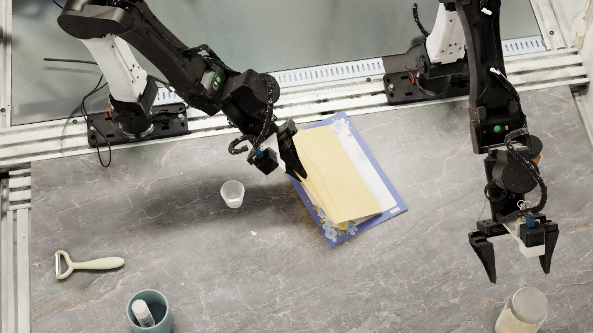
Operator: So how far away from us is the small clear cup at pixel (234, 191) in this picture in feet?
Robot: 6 ft
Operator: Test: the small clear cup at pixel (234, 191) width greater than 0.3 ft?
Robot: No
